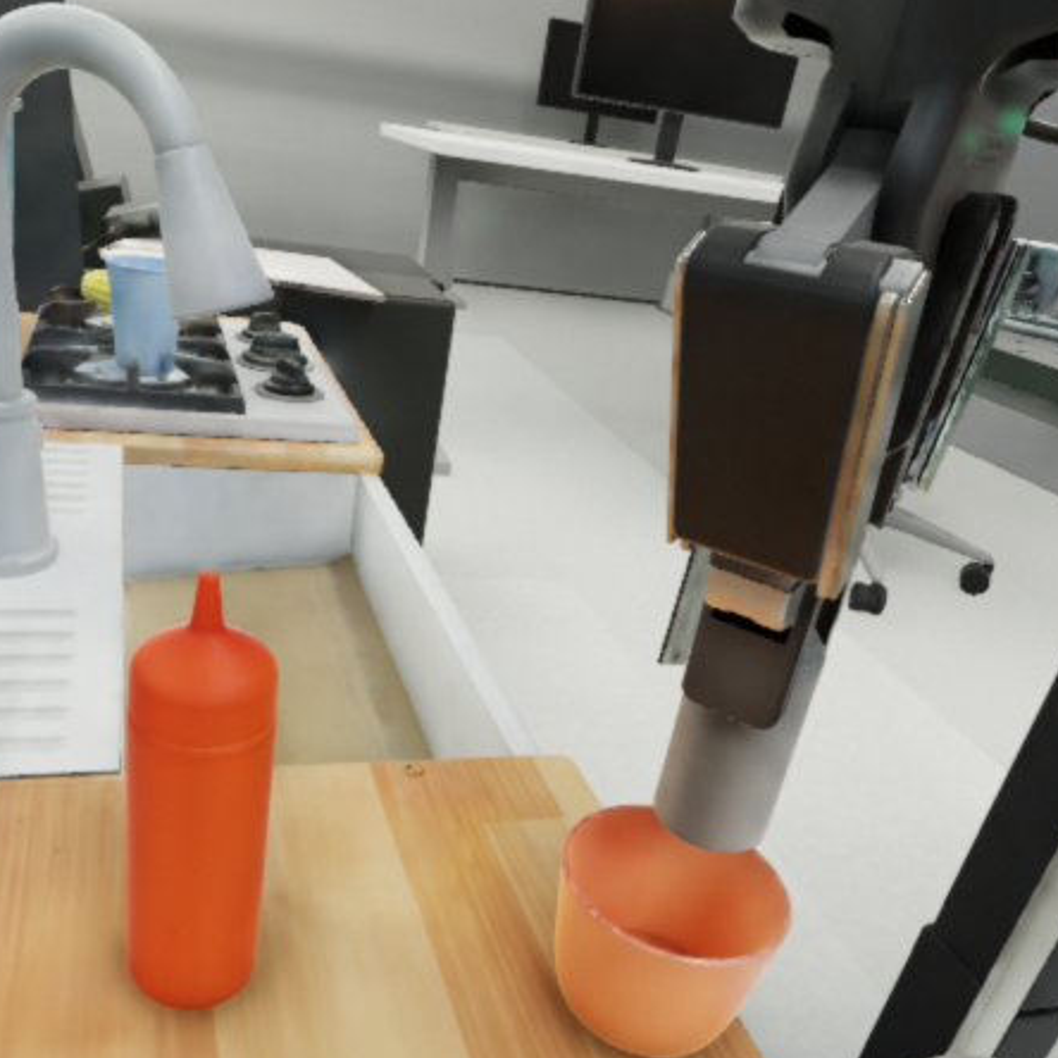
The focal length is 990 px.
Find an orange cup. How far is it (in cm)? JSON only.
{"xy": [627, 923], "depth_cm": 28.6}
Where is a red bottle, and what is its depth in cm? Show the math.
Location: (184, 797)
Edges: (126, 787), (271, 795)
Span in pixels = sqrt((271 - 126)^2 + (795 - 787)^2) = 145 px
Real span: about 3.2 cm
Distance = focal length * real span / span in pixels = 990 * 3.2 / 145 = 21.8 cm
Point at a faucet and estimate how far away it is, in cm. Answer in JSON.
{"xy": [15, 527], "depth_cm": 42.0}
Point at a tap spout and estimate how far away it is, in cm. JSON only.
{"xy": [113, 55], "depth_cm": 33.5}
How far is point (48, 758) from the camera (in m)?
0.321
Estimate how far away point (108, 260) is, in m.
0.625
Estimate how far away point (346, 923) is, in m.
0.278
